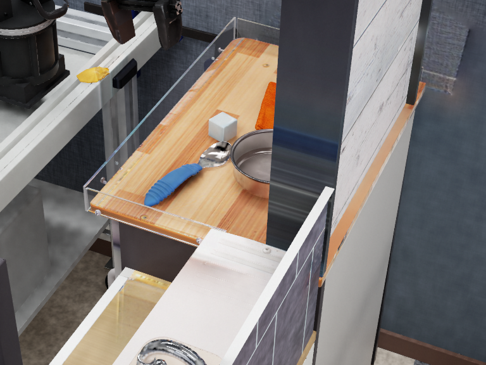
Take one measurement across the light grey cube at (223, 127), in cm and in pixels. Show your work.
Physical size: about 3.3 cm
Edges: (208, 127), (237, 127)
Size in the image = 237 - 208 = 29 px
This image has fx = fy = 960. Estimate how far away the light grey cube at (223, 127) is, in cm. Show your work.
Depth = focal length * physical size / size in the image = 960 * 3.3 / 29 = 109.2 cm
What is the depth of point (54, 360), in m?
0.96
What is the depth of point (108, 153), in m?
1.44
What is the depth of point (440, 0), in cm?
119.9
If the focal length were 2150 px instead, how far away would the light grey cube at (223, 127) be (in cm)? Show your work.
Depth = focal length * physical size / size in the image = 2150 * 3.3 / 29 = 244.7 cm
